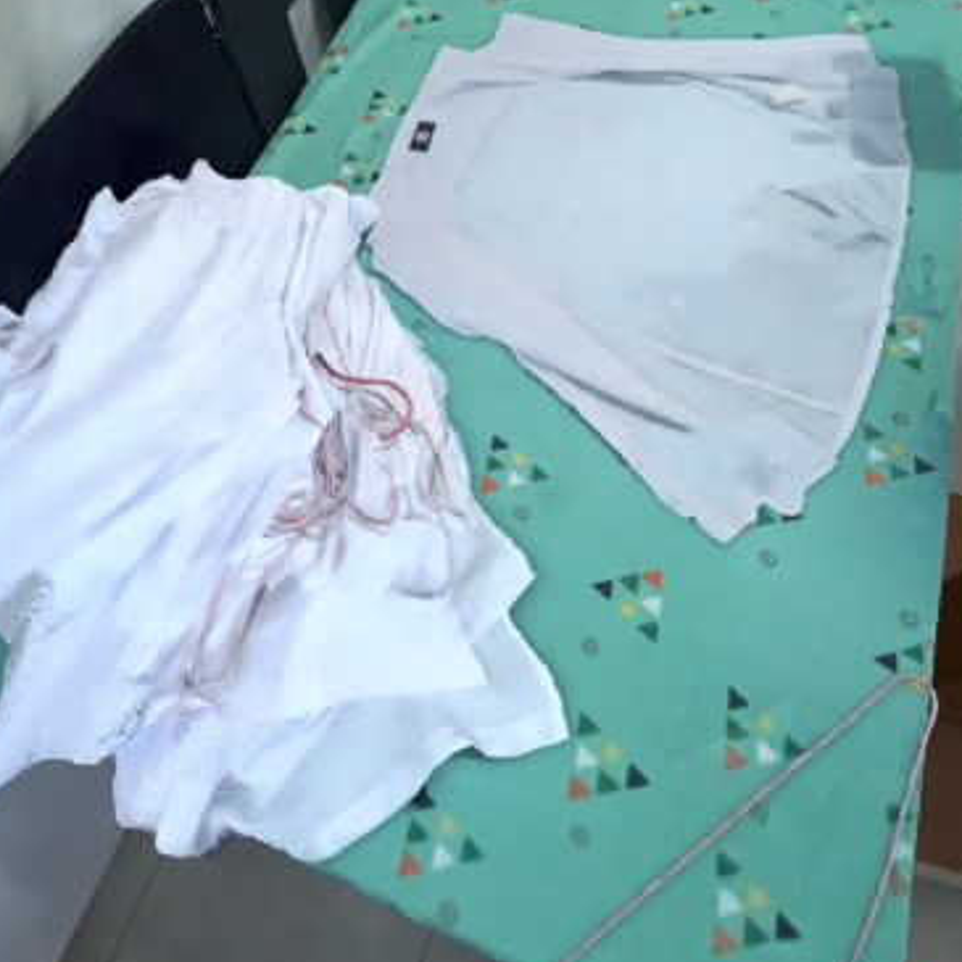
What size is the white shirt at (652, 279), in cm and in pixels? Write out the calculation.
True size ≈ 53.3 cm
Endpoints: (371, 262), (892, 294)
Apparent size = sqrt((892 - 371)^2 + (294 - 262)^2) = 522 px
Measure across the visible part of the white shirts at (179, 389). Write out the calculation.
True size ≈ 42.4 cm
Endpoints: (25, 616), (318, 187)
Apparent size = sqrt((318 - 25)^2 + (616 - 187)^2) = 520 px
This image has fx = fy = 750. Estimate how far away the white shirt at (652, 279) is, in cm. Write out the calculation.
Distance = focal length * true size / apparent size = 750 * 53.3 / 522 = 76.6 cm
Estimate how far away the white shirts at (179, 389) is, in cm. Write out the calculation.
Distance = focal length * true size / apparent size = 750 * 42.4 / 520 = 61.2 cm
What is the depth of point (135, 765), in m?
0.564
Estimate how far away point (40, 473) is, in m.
0.574
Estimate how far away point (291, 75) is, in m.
0.986
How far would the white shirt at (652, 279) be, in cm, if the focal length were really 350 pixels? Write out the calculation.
Distance = focal length * true size / apparent size = 350 * 53.3 / 522 = 35.7 cm
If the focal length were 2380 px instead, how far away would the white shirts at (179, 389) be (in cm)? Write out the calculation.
Distance = focal length * true size / apparent size = 2380 * 42.4 / 520 = 194.1 cm
